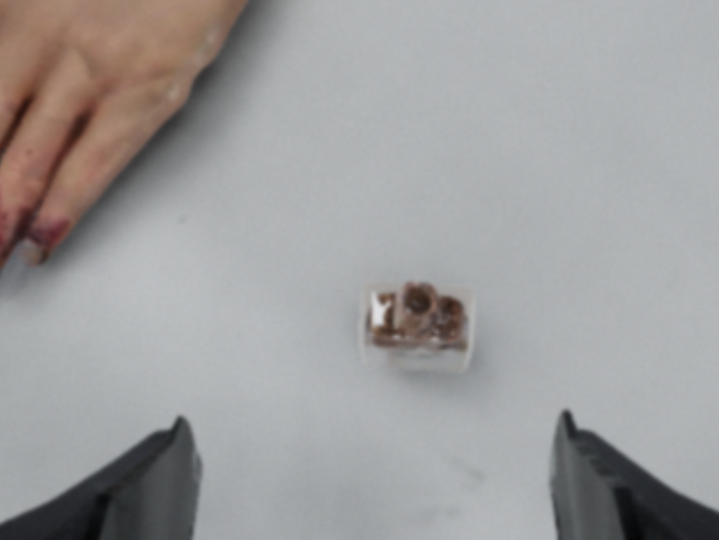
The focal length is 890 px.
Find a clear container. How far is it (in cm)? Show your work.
Pixel: (400, 309)
Endpoints: (358, 321), (473, 328)
Size in pixels = sqrt((473 - 358)**2 + (328 - 321)**2) = 115 px
Physical size ~ 3.4 cm
Depth = focal length * physical size / size in pixels = 890 * 3.4 / 115 = 26.3 cm
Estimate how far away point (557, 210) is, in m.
0.308
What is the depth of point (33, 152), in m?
0.275
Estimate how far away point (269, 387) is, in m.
0.293
